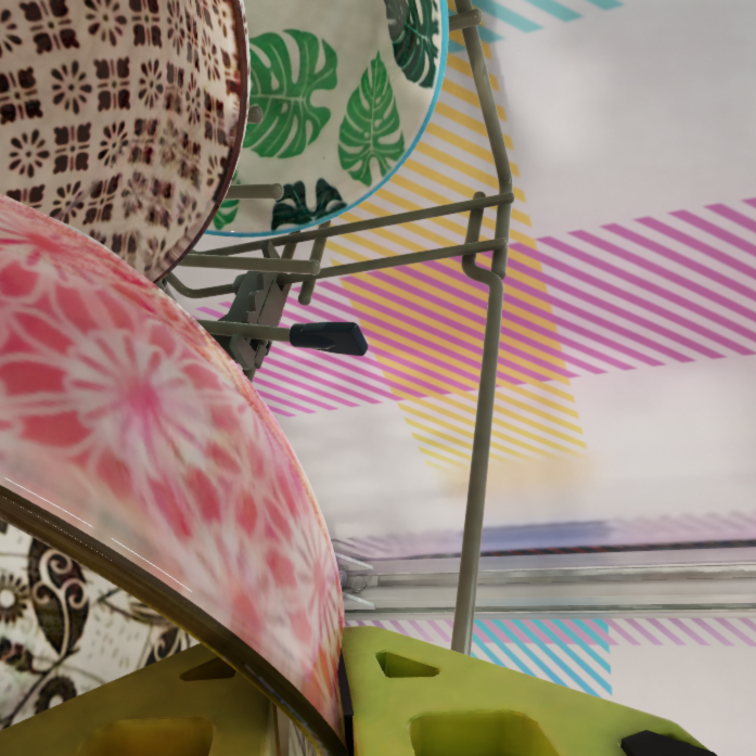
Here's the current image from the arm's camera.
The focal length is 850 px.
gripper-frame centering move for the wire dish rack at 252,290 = left by 2 cm, then down by 4 cm
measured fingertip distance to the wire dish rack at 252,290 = 22 cm
